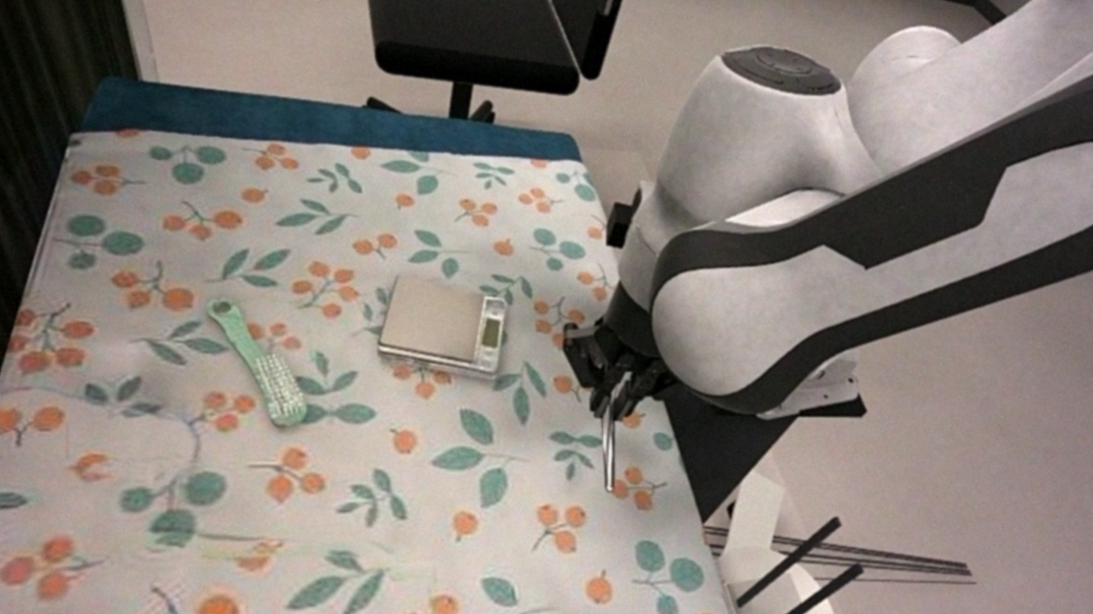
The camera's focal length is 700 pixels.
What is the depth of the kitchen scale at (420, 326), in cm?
71.8
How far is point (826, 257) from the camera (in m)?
0.288
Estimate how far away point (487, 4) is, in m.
1.683
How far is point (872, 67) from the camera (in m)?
0.595
